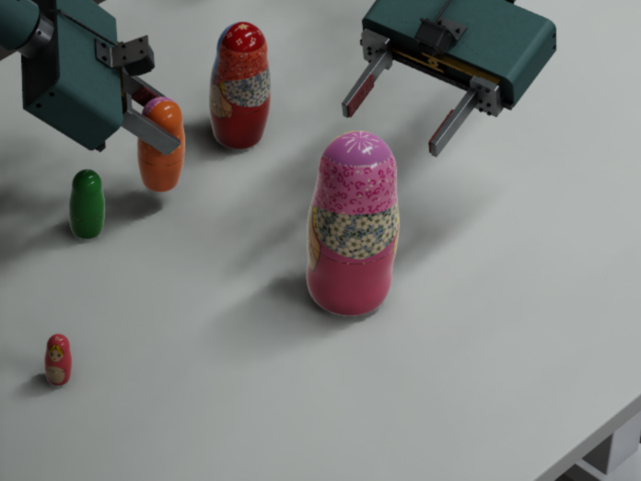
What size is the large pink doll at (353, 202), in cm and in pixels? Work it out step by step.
Actual size ≈ 11.5 cm
Endpoints: (353, 130), (353, 263)
Size in pixels = 263 − 130 = 133 px
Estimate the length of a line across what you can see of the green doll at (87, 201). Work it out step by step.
Actual size ≈ 4.7 cm
Endpoints: (87, 169), (87, 220)
Size in pixels = 220 − 169 = 51 px
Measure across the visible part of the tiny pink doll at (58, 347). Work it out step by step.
Actual size ≈ 3.3 cm
Endpoints: (58, 333), (58, 372)
Size in pixels = 372 − 333 = 39 px
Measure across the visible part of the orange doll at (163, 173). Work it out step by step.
Actual size ≈ 3.6 cm
Endpoints: (140, 172), (181, 174)
Size in pixels = √((181 − 140)² + (174 − 172)²) = 41 px
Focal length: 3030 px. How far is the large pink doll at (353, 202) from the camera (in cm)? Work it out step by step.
Depth = focal length × actual size ÷ size in pixels = 3030 × 11.5 ÷ 133 = 262.0 cm
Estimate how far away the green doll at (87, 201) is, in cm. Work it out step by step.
Depth = focal length × actual size ÷ size in pixels = 3030 × 4.7 ÷ 51 = 279.2 cm
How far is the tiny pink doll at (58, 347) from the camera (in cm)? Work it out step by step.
Depth = focal length × actual size ÷ size in pixels = 3030 × 3.3 ÷ 39 = 256.4 cm
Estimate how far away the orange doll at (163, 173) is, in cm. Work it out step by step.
Depth = focal length × actual size ÷ size in pixels = 3030 × 3.6 ÷ 41 = 266.0 cm
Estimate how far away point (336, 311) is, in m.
2.604
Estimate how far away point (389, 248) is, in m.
2.571
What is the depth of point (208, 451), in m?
2.475
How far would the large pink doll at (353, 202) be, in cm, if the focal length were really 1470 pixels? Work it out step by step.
Depth = focal length × actual size ÷ size in pixels = 1470 × 11.5 ÷ 133 = 127.1 cm
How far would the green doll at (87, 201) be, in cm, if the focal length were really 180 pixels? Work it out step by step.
Depth = focal length × actual size ÷ size in pixels = 180 × 4.7 ÷ 51 = 16.6 cm
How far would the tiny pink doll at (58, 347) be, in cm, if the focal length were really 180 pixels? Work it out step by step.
Depth = focal length × actual size ÷ size in pixels = 180 × 3.3 ÷ 39 = 15.2 cm
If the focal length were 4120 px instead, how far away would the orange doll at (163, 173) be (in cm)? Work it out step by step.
Depth = focal length × actual size ÷ size in pixels = 4120 × 3.6 ÷ 41 = 361.8 cm
